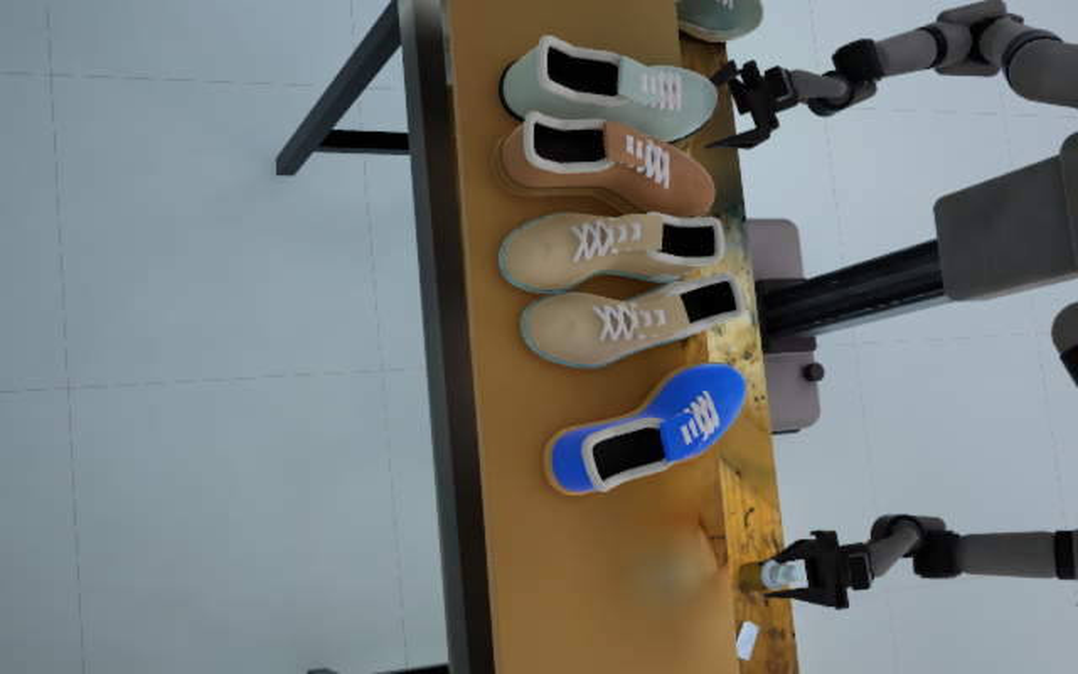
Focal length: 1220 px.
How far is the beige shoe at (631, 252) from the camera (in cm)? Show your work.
Actual size ~ 25.5 cm
Endpoints: (498, 252), (722, 252)
Size in the image = 722 - 498 = 224 px
Depth = focal length * actual size / size in the image = 1220 * 25.5 / 224 = 138.9 cm
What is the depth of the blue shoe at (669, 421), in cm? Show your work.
Actual size ~ 26.0 cm
Endpoints: (552, 485), (744, 382)
Size in the image = sqrt((744 - 552)**2 + (485 - 382)**2) = 218 px
Depth = focal length * actual size / size in the image = 1220 * 26.0 / 218 = 145.5 cm
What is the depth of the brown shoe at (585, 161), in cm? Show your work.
Actual size ~ 26.3 cm
Endpoints: (495, 145), (713, 185)
Size in the image = sqrt((713 - 495)**2 + (185 - 145)**2) = 222 px
Depth = focal length * actual size / size in the image = 1220 * 26.3 / 222 = 144.5 cm
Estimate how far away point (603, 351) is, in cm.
136.8
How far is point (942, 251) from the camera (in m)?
1.912
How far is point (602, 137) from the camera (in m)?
1.390
